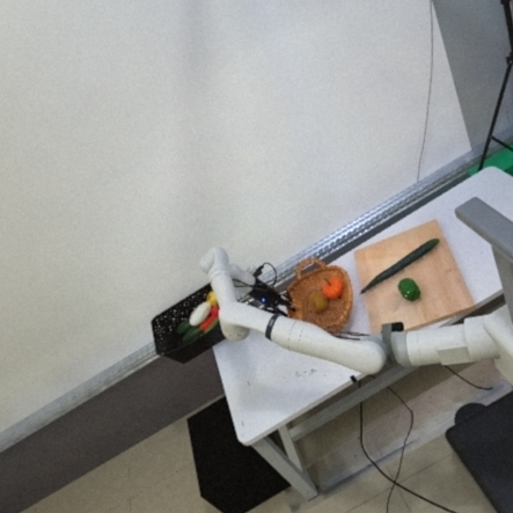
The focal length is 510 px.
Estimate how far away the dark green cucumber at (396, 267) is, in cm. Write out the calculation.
Actual size ≈ 35.6 cm
Edges: (360, 293), (438, 239)
Size in the image = sqrt((438 - 360)^2 + (293 - 239)^2) = 95 px
Distance = focal length * actual size / size in the image = 510 * 35.6 / 95 = 191.1 cm
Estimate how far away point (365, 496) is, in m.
2.019
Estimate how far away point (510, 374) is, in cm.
127.8
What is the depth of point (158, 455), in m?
2.660
